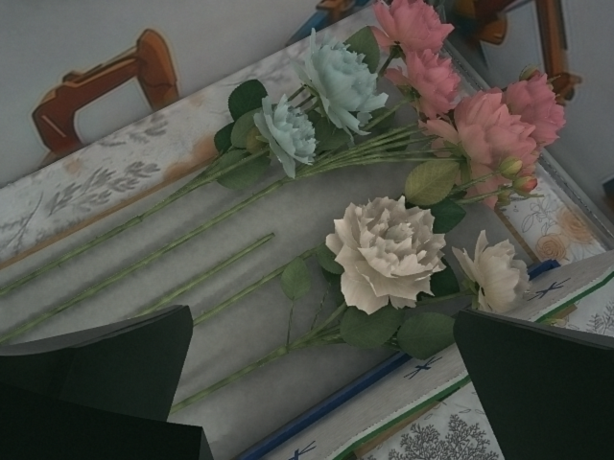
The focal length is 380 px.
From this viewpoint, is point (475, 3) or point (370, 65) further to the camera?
point (475, 3)

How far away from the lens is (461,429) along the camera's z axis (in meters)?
0.310

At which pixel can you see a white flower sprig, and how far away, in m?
(368,238), 0.248 m

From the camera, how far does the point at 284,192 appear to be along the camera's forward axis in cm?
35.7

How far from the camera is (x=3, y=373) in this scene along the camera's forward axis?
0.054 m

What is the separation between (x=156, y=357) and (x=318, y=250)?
21.9 cm

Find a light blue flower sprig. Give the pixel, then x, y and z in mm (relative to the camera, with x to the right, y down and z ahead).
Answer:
[256,116], at (-39, -89, 298)

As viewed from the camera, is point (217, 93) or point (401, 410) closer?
point (401, 410)

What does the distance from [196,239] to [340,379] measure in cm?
17.2

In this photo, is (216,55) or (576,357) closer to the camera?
(576,357)

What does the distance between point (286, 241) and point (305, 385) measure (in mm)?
121

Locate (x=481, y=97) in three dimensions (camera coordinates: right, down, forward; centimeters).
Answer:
(13.7, -10.5, 30.1)

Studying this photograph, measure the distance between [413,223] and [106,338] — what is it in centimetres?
21.8

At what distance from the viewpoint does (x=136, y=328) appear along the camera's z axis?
0.091 m

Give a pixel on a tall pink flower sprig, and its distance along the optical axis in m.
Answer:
(480, 116), 0.298 m

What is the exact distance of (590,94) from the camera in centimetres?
37.5

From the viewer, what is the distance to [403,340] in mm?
269

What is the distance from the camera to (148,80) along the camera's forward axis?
375 millimetres

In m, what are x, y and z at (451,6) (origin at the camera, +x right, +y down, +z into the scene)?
(0.178, -0.276, 0.472)

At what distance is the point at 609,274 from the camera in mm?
211
